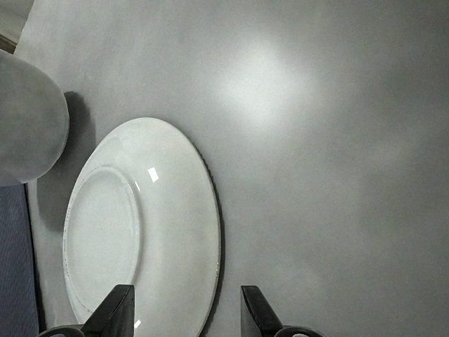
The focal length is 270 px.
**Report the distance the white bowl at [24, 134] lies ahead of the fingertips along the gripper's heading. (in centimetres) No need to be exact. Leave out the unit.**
15

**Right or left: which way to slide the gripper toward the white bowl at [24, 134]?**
left

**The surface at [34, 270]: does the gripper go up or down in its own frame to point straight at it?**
down

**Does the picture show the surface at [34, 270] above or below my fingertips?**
above

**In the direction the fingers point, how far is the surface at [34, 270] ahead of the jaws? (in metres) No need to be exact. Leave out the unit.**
0.23

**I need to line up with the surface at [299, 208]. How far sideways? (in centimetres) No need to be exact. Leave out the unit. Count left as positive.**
-5

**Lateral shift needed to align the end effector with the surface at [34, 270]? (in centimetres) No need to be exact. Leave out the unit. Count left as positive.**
19

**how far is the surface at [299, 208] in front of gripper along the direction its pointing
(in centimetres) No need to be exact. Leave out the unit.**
3

